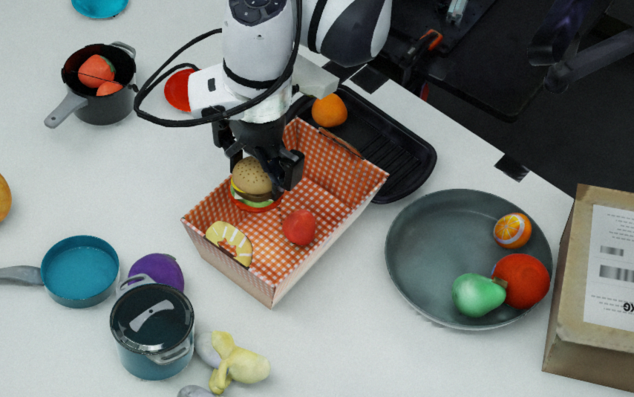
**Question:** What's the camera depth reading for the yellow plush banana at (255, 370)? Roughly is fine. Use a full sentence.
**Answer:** In this image, the depth of the yellow plush banana at (255, 370) is roughly 158 centimeters.

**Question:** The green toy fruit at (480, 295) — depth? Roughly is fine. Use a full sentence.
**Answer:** Measured from the camera, the green toy fruit at (480, 295) is 165 centimeters away.

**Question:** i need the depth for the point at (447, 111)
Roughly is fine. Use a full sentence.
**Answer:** The picture puts the point at (447, 111) at a depth of 298 centimeters.

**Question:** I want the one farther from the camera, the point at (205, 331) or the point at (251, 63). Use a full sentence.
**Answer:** Looking at the point at (205, 331) and the point at (251, 63), the one further back is the point at (205, 331).

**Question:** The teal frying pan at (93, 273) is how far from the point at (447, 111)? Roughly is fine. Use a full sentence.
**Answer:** distance from the point at (447, 111) to the teal frying pan at (93, 273) is roughly 146 centimeters

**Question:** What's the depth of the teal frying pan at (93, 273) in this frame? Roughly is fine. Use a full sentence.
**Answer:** The distance from the camera to the teal frying pan at (93, 273) comes out to 172 centimeters.

